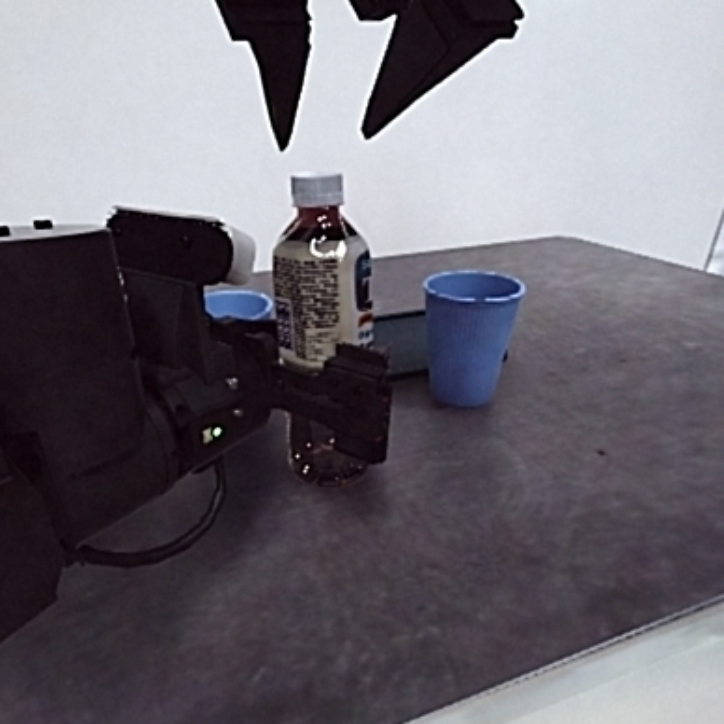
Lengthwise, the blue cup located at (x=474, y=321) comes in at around 12.7 cm.
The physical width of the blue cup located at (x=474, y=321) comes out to 6.8 cm.
